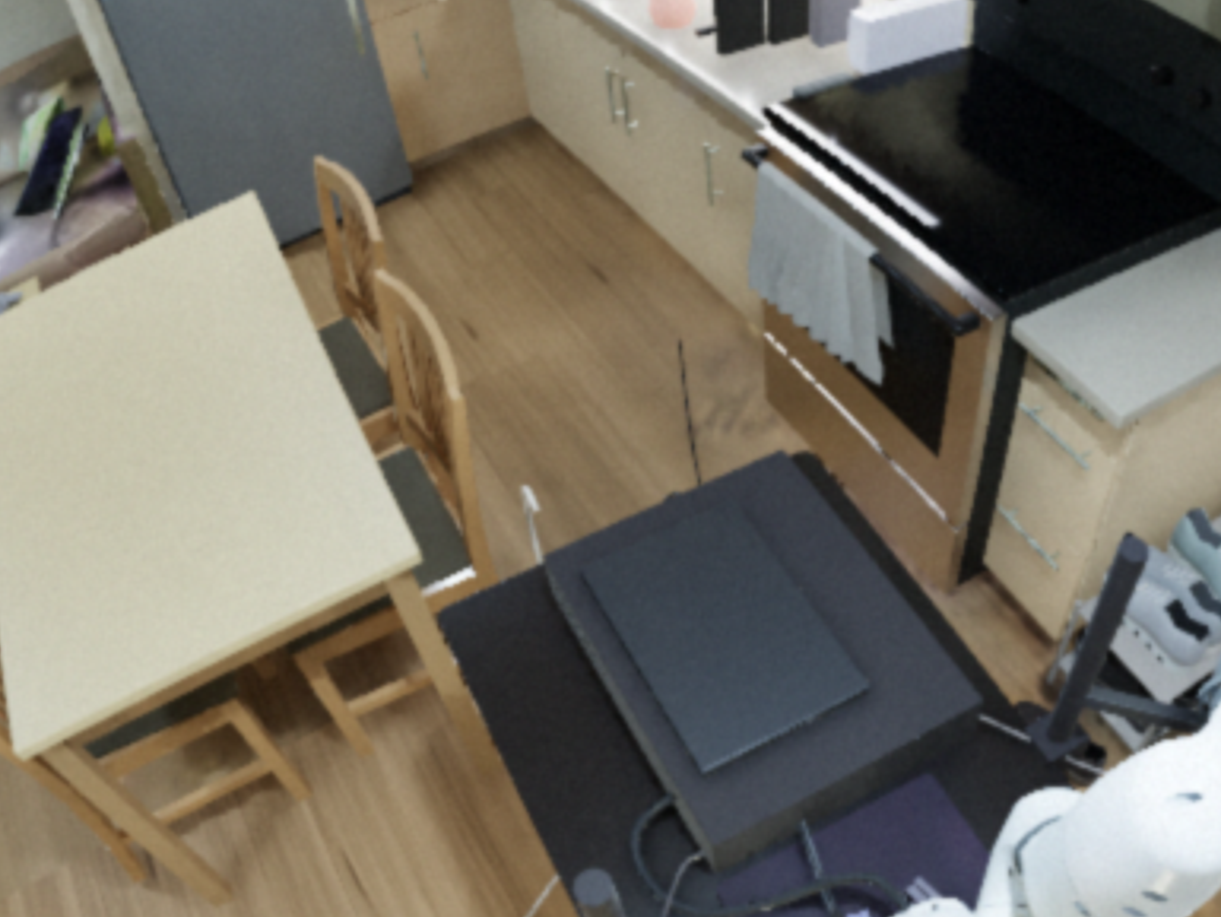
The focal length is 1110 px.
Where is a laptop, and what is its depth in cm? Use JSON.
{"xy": [721, 582], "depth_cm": 141.0}
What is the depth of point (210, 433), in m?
1.934
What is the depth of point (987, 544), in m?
2.402
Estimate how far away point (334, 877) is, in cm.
224.3
